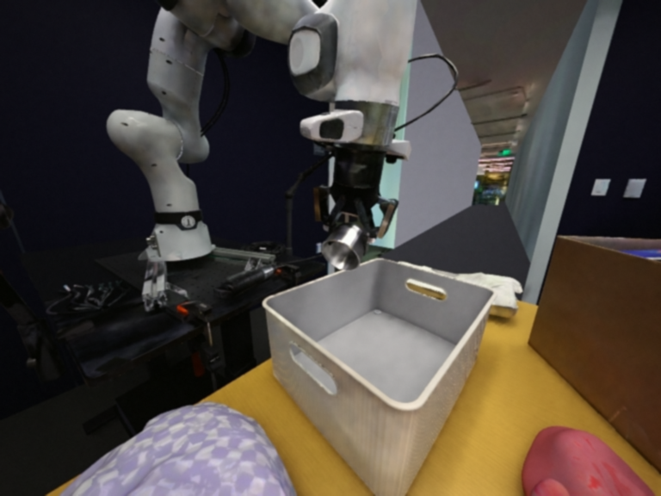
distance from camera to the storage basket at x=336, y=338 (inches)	21
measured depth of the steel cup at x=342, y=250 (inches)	17
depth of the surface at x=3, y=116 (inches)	36
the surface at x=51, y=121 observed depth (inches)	40
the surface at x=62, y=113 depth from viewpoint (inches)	41
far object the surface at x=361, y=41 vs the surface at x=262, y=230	surface at x=262, y=230
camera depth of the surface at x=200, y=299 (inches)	20
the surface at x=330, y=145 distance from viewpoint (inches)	16
